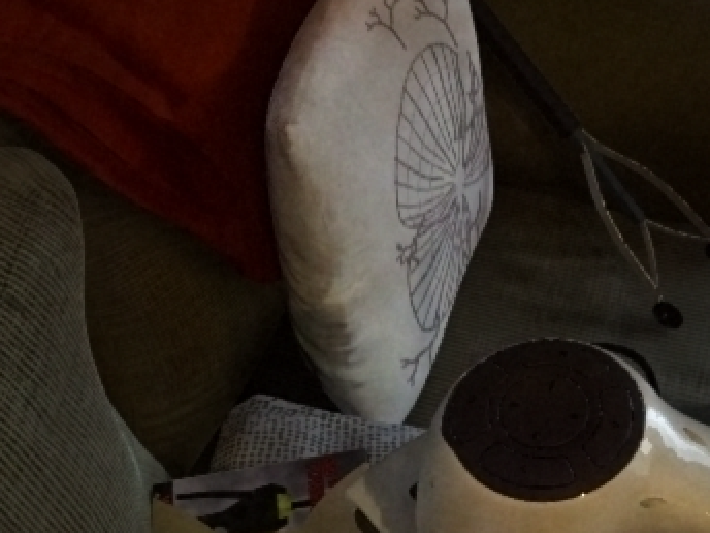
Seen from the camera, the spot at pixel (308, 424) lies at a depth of 115.6 centimeters.
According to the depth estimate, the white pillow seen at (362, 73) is 109.6 centimeters from the camera.
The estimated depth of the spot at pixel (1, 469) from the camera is 85.7 centimeters.
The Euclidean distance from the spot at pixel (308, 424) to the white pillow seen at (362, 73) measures 29.1 centimeters.
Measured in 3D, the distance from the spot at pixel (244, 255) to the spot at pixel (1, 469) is 33.7 centimeters.
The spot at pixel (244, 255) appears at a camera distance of 113.6 centimeters.
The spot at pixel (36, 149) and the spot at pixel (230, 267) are 23.6 centimeters apart.
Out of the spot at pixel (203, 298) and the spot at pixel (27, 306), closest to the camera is the spot at pixel (27, 306).
